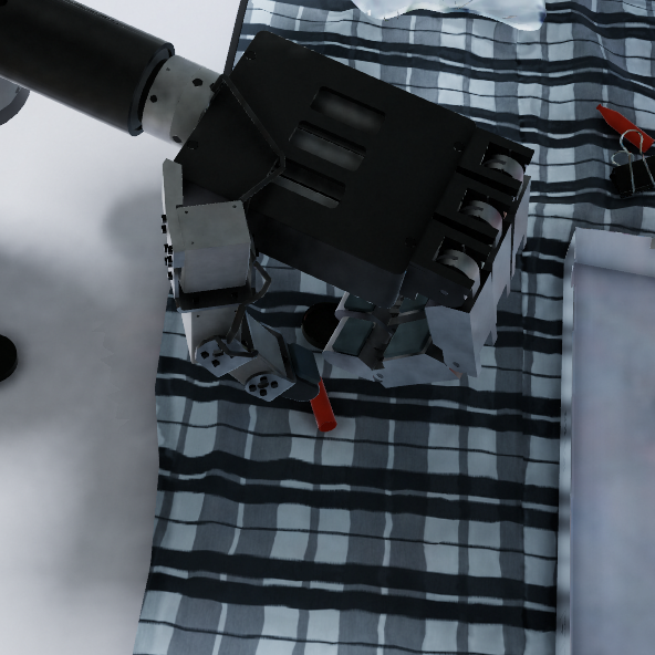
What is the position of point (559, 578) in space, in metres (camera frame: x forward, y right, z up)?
(0.651, 0.124, -0.134)

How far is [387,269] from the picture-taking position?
557 millimetres

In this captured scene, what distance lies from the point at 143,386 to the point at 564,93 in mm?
379

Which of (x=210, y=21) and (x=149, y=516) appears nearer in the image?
(x=149, y=516)

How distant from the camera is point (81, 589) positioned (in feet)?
2.120

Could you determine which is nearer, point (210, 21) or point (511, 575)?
point (511, 575)

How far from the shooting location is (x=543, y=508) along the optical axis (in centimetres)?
68.1

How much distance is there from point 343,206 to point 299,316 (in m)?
0.190

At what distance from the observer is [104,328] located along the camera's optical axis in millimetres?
745

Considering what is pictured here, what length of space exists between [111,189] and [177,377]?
0.164 meters

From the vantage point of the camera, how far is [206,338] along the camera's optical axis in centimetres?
59.0

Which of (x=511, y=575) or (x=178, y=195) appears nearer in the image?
(x=178, y=195)

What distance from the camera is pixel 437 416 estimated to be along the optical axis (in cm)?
71.4

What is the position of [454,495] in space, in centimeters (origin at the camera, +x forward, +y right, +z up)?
(68.4, 7.1, -9.4)

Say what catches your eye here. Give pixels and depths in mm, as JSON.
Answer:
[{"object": "black binder clip", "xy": [627, 179], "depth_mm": 812}]

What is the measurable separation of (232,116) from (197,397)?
0.621ft

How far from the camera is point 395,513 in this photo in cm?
67.5

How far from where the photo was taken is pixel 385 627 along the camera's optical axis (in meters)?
0.636
